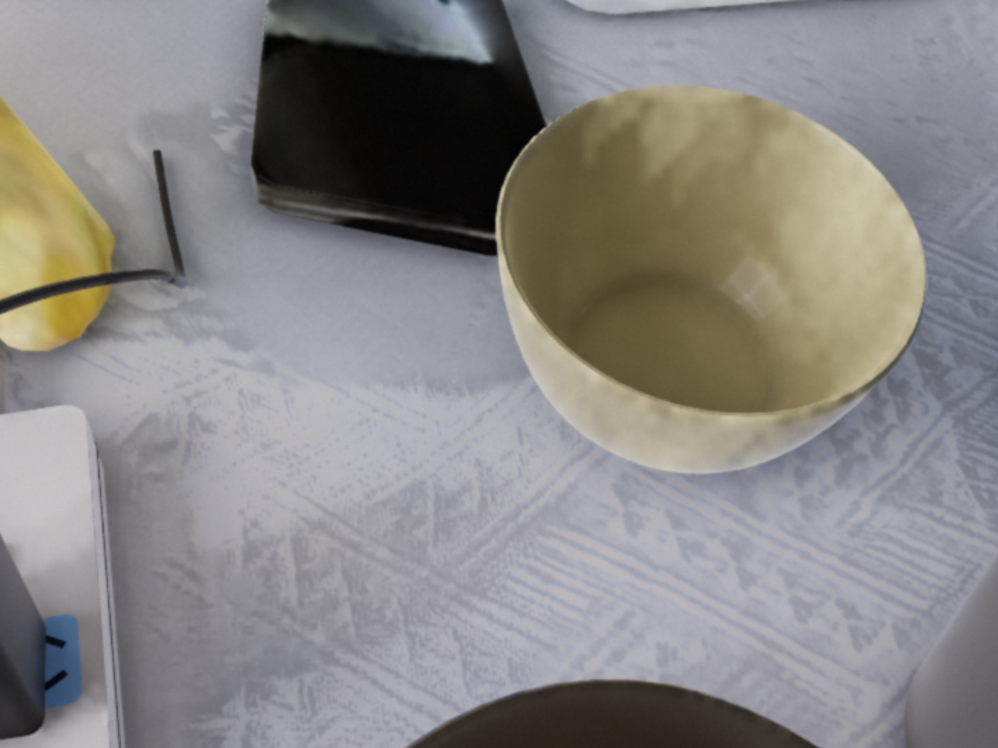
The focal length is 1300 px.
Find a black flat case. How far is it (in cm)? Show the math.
Position in the image: (369, 63)
Edges: (257, 96), (545, 123)
Size in pixels = sqrt((545 - 257)^2 + (123 - 96)^2) = 289 px
Real size ≈ 10.0 cm
Distance from the camera = focal length * real size / size in pixels = 1300 * 10.0 / 289 = 45.0 cm
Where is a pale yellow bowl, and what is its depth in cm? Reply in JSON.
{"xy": [783, 281], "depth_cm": 41.2}
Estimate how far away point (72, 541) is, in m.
0.33
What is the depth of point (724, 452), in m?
0.34
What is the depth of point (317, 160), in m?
0.43
